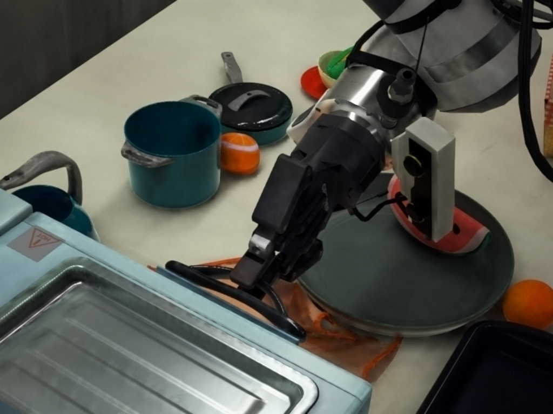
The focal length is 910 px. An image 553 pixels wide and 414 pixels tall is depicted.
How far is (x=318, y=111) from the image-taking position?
822mm

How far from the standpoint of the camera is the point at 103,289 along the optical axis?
695mm

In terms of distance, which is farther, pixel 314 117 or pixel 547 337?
pixel 547 337

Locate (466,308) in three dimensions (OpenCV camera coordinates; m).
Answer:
(0.200, 0.107, 0.965)

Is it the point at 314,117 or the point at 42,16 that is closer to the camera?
the point at 314,117

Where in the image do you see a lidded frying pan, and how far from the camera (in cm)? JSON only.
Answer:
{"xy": [241, 107], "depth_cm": 117.9}

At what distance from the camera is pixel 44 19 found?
1.354 meters

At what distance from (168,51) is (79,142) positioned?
25.4 cm

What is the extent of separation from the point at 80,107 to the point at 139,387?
680 mm

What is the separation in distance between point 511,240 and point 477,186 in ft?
0.338

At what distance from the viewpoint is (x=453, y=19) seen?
732mm

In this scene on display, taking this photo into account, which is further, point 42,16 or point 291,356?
point 42,16

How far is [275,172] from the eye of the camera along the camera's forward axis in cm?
72.5

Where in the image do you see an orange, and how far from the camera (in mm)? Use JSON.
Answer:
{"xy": [238, 152], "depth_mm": 1106}

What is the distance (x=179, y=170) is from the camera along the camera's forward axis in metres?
1.035

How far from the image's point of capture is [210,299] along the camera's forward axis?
71.4 centimetres

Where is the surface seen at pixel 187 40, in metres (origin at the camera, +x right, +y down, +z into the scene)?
(-0.135, -0.253, 1.384)

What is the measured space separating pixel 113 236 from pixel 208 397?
1.466 feet

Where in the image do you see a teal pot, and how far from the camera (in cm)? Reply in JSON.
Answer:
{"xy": [163, 151], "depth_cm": 114.7}

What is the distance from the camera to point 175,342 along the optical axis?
66.2 cm
